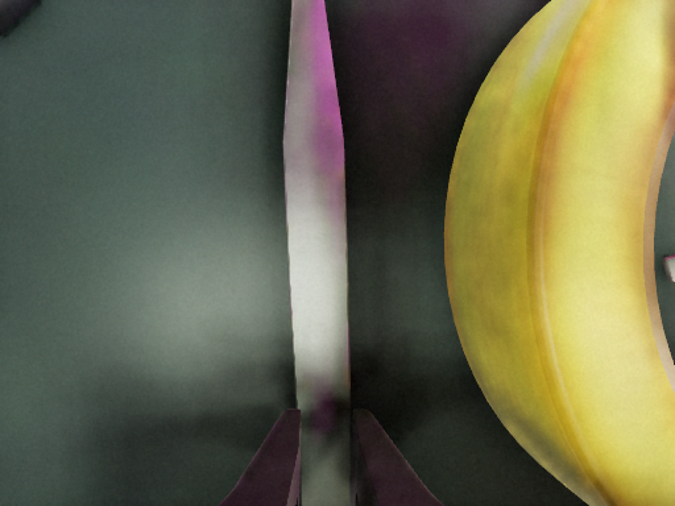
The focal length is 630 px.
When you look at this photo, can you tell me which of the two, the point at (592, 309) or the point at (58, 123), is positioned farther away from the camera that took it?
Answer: the point at (58, 123)
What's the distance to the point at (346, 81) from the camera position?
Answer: 11.7cm
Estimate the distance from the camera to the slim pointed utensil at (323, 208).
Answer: 11.4cm
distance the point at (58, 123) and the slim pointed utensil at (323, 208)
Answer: 5.1cm
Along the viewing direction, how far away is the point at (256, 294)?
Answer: 11.8cm
